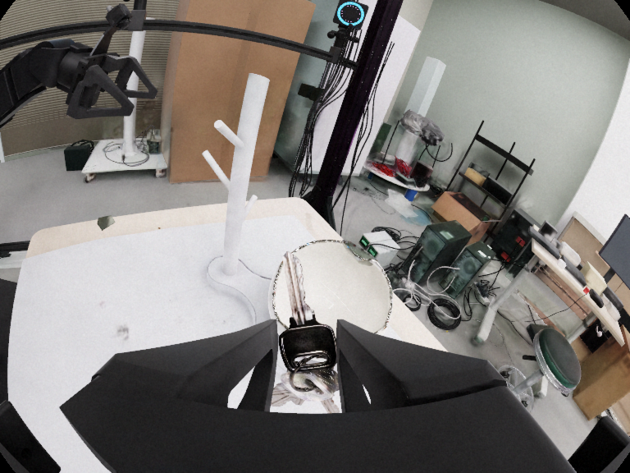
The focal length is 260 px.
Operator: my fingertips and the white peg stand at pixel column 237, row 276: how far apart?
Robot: Around 0.249 metres to the white peg stand at pixel column 237, row 276.
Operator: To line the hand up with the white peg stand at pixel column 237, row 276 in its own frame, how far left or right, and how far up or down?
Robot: The in-plane displacement from the gripper axis to the white peg stand at pixel column 237, row 276 amounts to 0.099 metres to the left and 0.055 metres down.
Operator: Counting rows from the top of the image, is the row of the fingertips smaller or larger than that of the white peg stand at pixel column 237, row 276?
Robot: The row number is larger for the fingertips.
